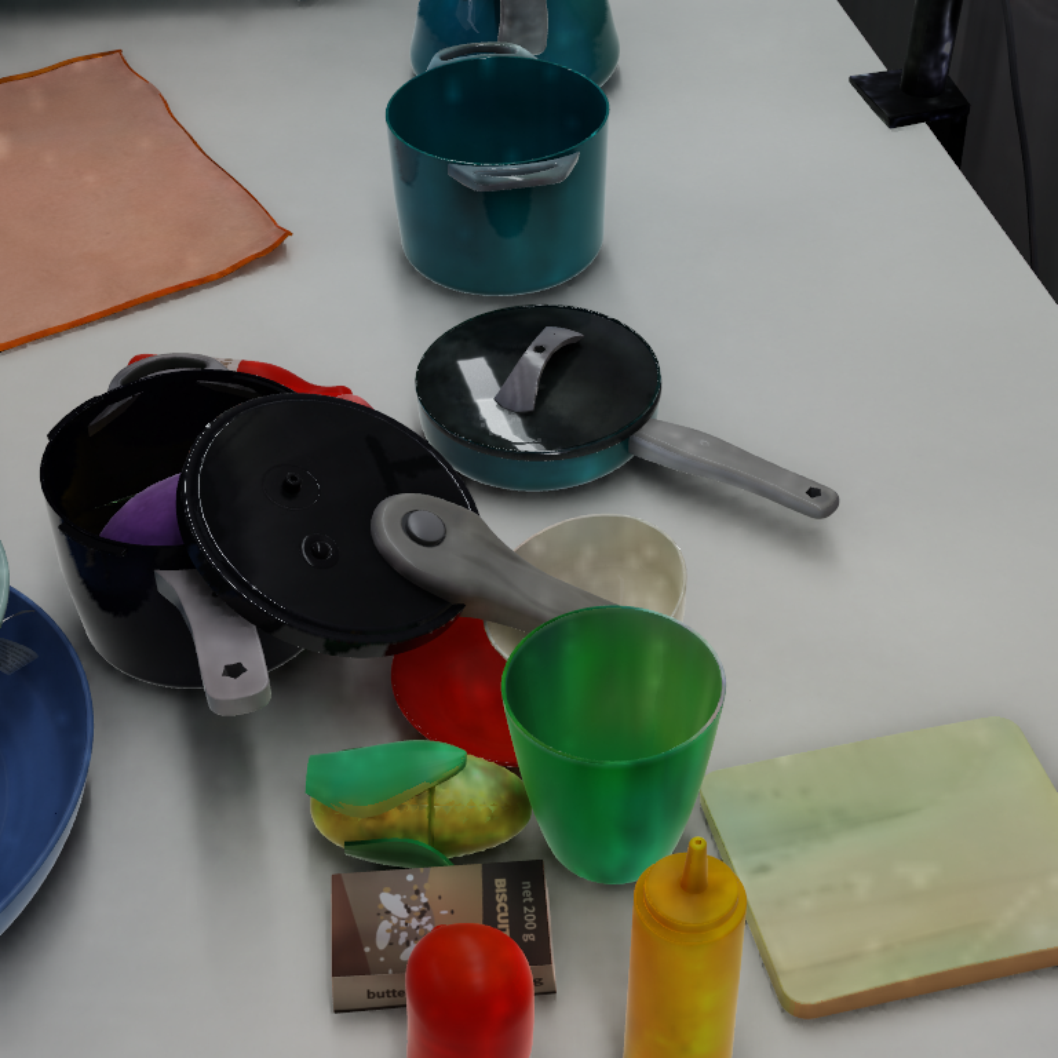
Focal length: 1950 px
Quick check: width of the teal pot at (522, 201)? Answer in millimeters. Leave out the unit.
108

Say the depth of the teal pan at (809, 502). Answer in millimeters. Leave out the unit.
830

From the camera, how far is the yellow squeeze bottle at (707, 894)? Answer in millimeters. Leave out the unit.
586

What distance separates the black lid at (367, 518) from the camera? Answer in millimeters. Leave out the unit.
744

